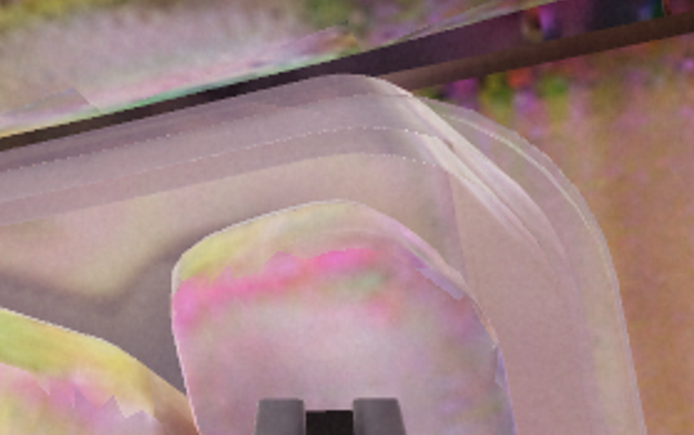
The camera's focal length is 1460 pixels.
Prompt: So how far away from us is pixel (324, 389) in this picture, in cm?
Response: 17.3 cm

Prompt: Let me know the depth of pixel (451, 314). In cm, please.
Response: 17.2 cm

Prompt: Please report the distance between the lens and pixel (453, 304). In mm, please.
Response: 172 mm

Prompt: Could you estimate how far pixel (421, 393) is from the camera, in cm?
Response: 17.3 cm

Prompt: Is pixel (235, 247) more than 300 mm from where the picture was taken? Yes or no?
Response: no

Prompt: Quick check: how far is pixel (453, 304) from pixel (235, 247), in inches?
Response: 1.1 in

